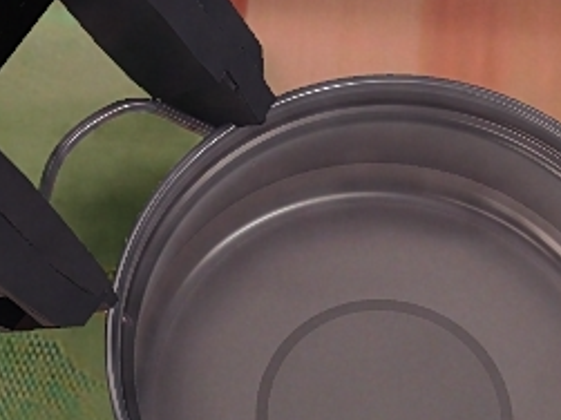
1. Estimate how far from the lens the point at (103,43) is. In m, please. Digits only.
0.936
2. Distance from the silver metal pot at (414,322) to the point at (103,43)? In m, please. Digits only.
0.071
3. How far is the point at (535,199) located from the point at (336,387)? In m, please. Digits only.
0.046
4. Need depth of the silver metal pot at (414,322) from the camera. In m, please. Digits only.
0.953
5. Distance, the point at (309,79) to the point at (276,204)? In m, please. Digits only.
0.048
